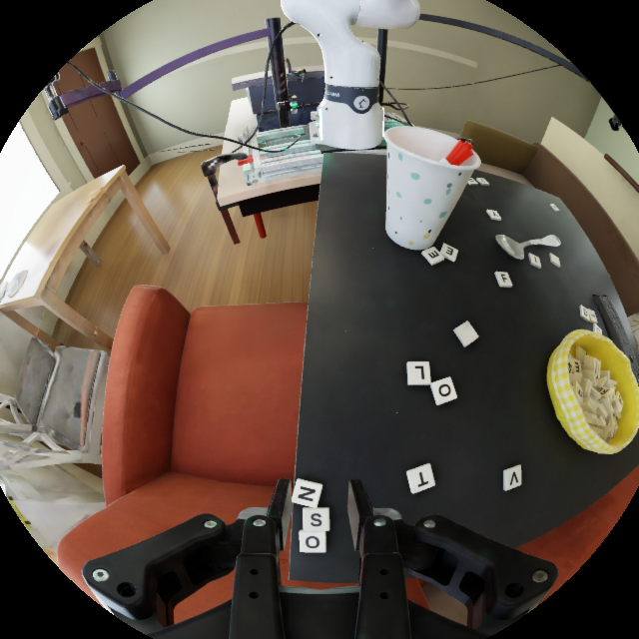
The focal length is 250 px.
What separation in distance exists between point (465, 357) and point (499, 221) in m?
0.23

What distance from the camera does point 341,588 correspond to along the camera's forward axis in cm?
4.0

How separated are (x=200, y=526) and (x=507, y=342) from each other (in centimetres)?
26.5

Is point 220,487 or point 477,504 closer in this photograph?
point 477,504

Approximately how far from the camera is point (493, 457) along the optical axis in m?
0.15

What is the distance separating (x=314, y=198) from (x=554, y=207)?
21.07 inches

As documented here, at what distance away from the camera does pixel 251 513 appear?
0.08m

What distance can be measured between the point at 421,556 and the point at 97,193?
5.040 ft

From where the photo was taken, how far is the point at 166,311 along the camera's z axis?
61.3cm

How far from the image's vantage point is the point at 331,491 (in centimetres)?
14.8

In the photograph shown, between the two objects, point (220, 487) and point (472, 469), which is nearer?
point (472, 469)

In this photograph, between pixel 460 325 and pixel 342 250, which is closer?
pixel 460 325

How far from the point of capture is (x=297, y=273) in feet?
4.50

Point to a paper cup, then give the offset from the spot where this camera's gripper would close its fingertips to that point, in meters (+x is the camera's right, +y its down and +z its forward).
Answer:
(418, 201), offset (0.085, -0.196, 0.074)

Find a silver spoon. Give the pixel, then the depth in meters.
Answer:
[515, 252], 0.242 meters

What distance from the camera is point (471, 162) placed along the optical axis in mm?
165

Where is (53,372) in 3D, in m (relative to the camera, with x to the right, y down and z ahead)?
(-1.164, 0.234, 0.616)

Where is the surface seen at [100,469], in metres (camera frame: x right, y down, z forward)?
(-1.238, 0.849, 0.822)

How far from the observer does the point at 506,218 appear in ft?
0.91

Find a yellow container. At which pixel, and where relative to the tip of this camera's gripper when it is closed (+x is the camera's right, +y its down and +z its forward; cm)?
[555,383], offset (21.0, -3.7, 3.3)
